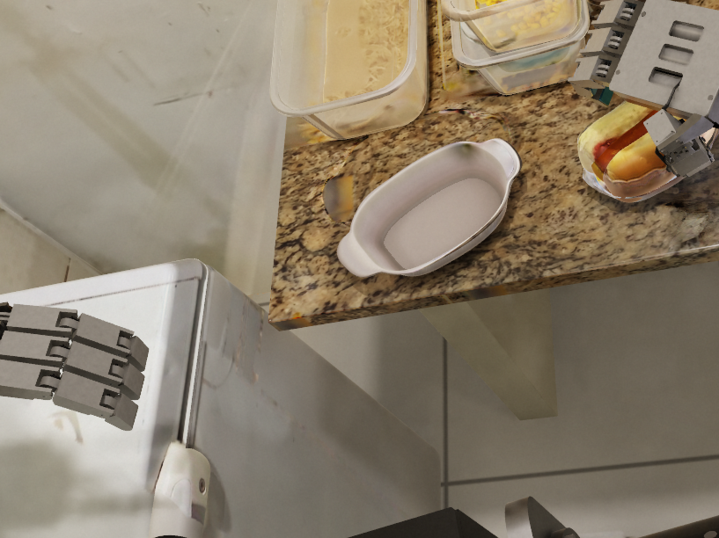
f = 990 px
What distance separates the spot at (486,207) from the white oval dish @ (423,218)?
roughly 0.08 meters
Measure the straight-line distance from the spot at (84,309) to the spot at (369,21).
I'd say 0.55 meters.
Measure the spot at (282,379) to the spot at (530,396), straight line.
Close to 0.60 meters.
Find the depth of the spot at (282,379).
Its depth is about 1.47 meters.
